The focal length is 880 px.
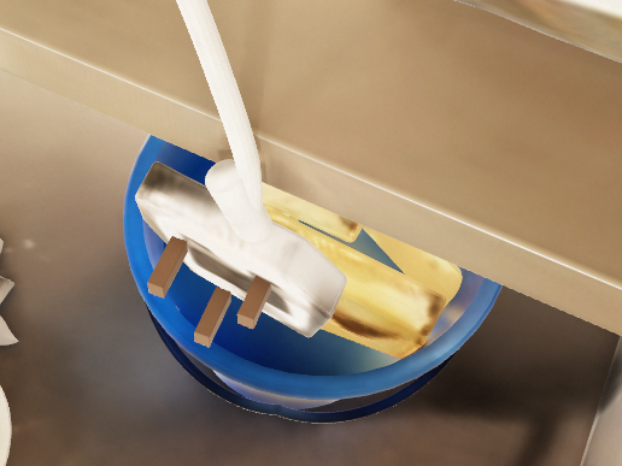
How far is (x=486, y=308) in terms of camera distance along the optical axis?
2.006 ft

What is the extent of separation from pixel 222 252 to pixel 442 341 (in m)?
0.348

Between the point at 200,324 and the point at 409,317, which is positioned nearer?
the point at 200,324

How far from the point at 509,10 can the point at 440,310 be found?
1.265 feet

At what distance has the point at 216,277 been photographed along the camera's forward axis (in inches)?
12.00

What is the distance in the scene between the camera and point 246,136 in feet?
0.787

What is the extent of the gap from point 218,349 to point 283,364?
83 millimetres

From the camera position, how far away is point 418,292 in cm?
62.4

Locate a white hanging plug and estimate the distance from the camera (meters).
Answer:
[275, 284], 0.277 meters

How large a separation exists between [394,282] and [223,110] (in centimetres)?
40.7

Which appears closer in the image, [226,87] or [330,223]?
[226,87]

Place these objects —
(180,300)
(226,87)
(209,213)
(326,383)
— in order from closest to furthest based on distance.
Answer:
(226,87) < (209,213) < (326,383) < (180,300)

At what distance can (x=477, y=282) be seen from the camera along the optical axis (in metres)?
0.631

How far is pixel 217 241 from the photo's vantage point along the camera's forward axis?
27.4 centimetres

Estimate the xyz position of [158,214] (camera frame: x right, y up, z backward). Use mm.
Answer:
(-49, 6, -281)

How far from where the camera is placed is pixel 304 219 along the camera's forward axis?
65.4 centimetres

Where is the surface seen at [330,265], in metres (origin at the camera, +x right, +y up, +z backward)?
(0.006, -0.010, -0.279)

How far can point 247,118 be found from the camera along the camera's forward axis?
0.238 meters
